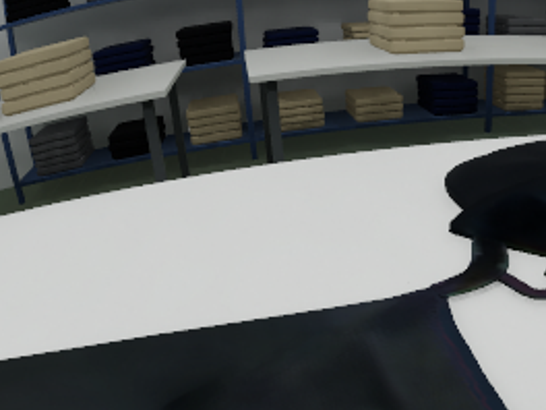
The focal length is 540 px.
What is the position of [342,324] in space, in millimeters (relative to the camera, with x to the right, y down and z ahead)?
(61, 106, 472)

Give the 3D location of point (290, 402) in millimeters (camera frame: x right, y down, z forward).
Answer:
(10, 149, 391)

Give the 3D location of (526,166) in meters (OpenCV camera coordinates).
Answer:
(0.325, -0.056, 0.644)

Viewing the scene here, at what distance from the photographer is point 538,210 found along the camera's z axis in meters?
0.57

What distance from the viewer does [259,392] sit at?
407 millimetres

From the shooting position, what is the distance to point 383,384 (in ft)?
1.29

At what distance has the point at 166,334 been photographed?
50.7cm

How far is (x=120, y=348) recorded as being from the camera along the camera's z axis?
1.604 feet

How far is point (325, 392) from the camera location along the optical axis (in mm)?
397

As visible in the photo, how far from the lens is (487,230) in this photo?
1.943 feet

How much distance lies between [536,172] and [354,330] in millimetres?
341

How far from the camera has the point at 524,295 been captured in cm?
47.7

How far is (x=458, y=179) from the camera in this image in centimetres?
72.2
